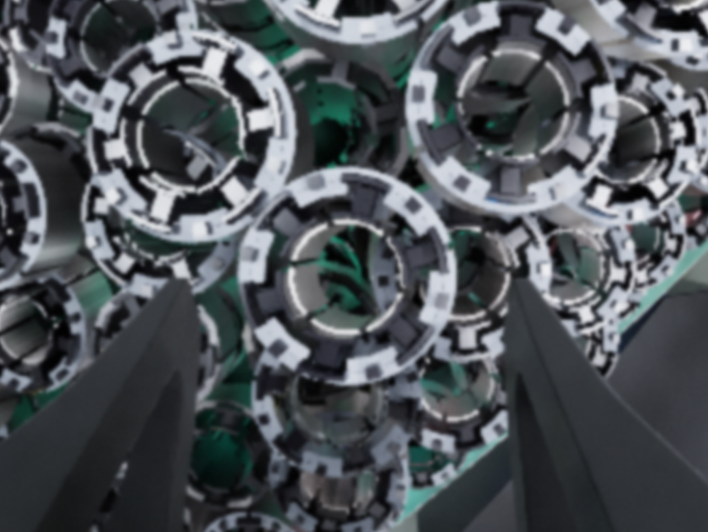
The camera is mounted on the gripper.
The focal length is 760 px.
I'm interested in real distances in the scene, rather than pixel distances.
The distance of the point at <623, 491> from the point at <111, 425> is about 60 mm.
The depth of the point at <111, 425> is 89 mm.
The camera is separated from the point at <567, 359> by 97 mm.
